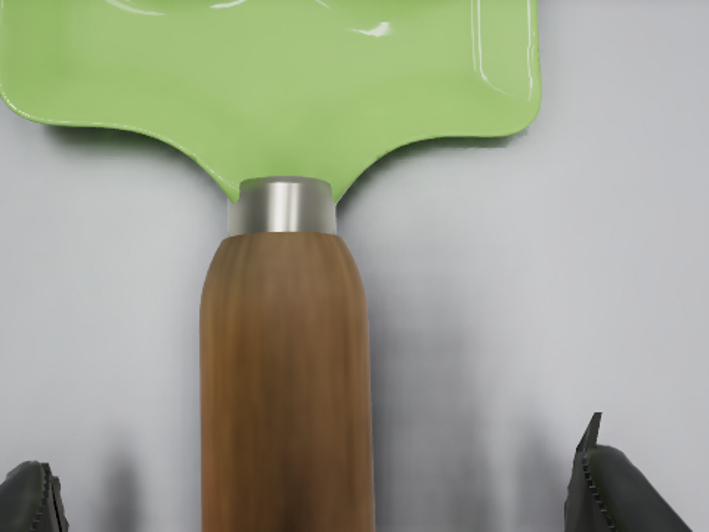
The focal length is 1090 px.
camera range to the spot at pixel (217, 144): 13.9 centimetres
distance the spot at pixel (601, 333) to the spot at pixel (43, 235): 7.8 centimetres
camera-to-spot at pixel (708, 481) distance: 14.9 centimetres
